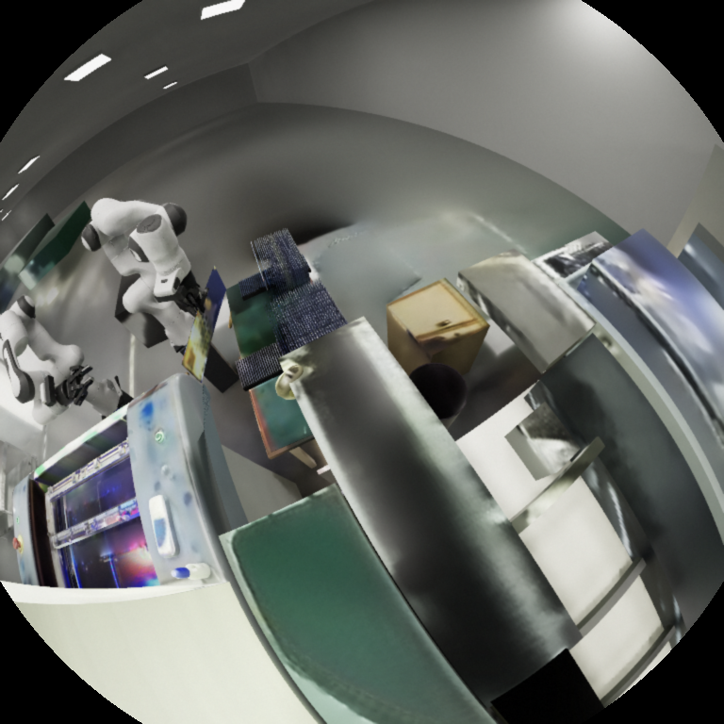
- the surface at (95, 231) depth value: 24.2 in
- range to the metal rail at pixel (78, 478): 19.5 in
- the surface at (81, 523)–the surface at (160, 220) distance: 31.9 in
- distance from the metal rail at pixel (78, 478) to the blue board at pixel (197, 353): 21.5 in
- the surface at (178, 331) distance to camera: 44.6 in
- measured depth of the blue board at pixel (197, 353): 30.3 in
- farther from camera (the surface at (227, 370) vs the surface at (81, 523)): the surface at (227, 370)
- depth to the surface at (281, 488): 37.3 in
